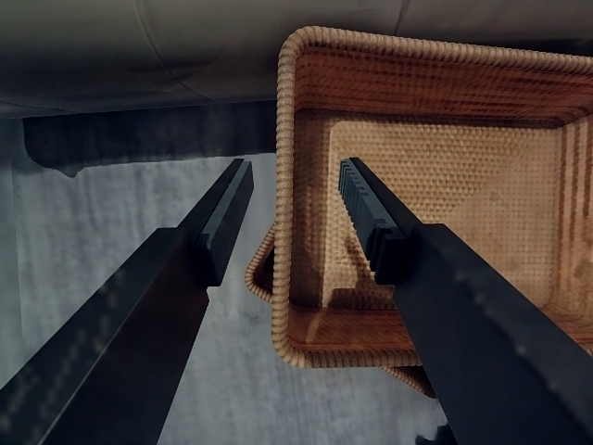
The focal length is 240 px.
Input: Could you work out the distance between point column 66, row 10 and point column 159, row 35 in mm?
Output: 74 mm
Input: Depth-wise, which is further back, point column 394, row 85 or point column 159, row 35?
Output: point column 394, row 85
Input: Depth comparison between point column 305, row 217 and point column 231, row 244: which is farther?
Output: point column 305, row 217
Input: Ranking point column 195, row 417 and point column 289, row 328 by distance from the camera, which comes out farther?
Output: point column 195, row 417
